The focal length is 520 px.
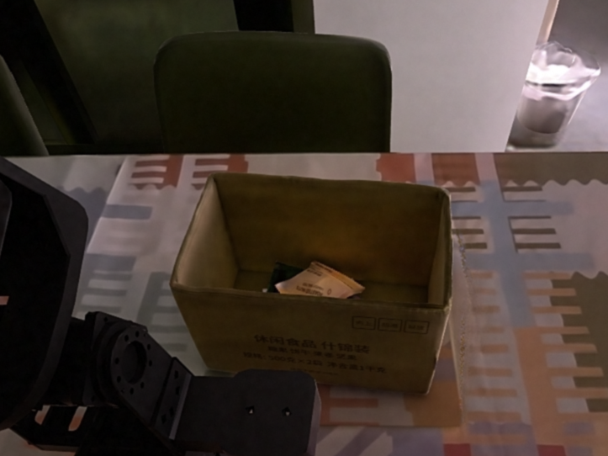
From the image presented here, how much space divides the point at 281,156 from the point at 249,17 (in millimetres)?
898

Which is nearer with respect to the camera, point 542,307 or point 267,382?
point 267,382

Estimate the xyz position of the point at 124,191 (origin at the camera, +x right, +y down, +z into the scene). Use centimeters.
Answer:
(-25.2, -5.1, 74.5)

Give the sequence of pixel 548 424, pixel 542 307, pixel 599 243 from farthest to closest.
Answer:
1. pixel 599 243
2. pixel 542 307
3. pixel 548 424

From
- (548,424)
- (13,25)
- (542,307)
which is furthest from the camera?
(13,25)

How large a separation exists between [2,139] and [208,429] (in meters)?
0.805

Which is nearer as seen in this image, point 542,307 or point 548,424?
point 548,424

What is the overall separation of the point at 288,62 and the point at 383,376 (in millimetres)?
499

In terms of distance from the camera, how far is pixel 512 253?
0.619 m

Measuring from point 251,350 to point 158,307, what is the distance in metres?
0.168

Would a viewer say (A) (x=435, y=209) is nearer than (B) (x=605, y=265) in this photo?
Yes

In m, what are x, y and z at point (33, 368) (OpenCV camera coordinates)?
(-0.114, 0.059, 0.218)

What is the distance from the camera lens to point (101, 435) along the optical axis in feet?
0.995

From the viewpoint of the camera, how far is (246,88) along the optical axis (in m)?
0.820

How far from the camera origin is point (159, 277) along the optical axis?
637 millimetres

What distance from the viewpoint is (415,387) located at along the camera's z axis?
49.6cm

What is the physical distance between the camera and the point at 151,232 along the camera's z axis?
0.688 metres

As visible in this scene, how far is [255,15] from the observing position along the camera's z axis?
150.8 cm

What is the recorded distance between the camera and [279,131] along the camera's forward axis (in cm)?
86.0

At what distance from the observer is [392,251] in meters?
0.559

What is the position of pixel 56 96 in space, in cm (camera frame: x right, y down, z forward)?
(-80.7, -42.7, 175.3)

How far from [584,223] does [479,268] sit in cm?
15.6

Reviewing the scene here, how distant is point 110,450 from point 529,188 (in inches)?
23.65
